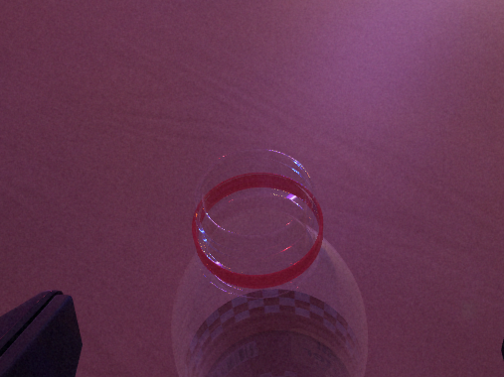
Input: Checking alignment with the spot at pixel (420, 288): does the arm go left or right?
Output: right
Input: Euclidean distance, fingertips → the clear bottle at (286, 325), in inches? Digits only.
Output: 3.2
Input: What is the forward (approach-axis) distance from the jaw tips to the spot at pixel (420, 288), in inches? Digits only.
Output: 10.3
